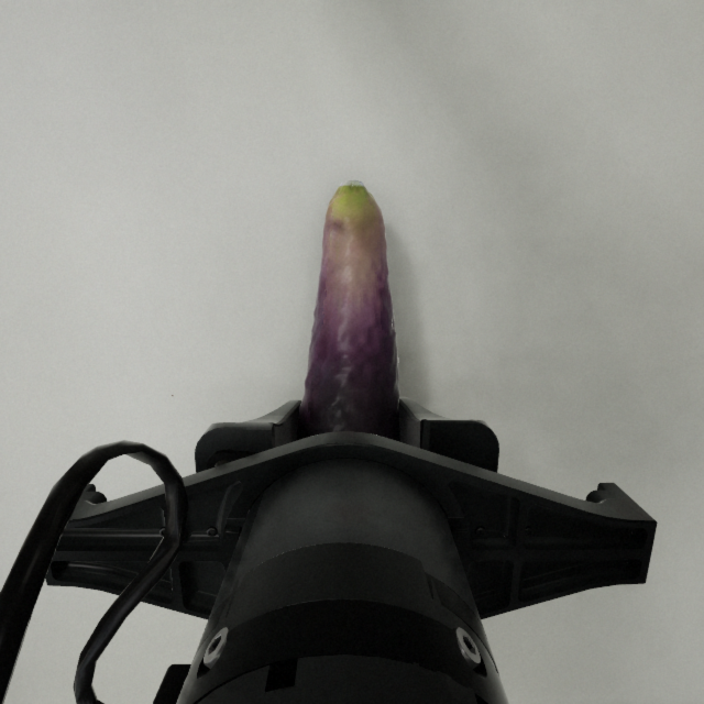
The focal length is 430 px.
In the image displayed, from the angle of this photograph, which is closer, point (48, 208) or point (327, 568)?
point (327, 568)

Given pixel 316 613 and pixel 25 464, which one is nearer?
pixel 316 613

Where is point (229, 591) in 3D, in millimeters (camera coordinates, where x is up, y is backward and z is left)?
(-44, -80, 23)

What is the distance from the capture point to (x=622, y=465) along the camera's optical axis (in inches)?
9.44

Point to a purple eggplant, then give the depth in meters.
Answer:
(355, 325), 0.172 meters

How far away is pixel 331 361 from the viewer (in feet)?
0.568

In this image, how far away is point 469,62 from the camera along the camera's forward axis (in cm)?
22.1

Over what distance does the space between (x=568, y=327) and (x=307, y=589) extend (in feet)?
0.696

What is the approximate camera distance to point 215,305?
23.0cm

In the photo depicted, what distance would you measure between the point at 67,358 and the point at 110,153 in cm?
11.0

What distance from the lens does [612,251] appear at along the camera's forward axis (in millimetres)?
230

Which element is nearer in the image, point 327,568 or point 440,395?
point 327,568

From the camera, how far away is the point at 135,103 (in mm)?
222

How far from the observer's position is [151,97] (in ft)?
0.726

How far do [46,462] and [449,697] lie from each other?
256 millimetres

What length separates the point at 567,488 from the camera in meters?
0.241

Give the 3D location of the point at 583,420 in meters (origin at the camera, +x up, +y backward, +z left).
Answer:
(-0.038, -0.238, -0.128)

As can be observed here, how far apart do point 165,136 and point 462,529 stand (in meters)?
0.230
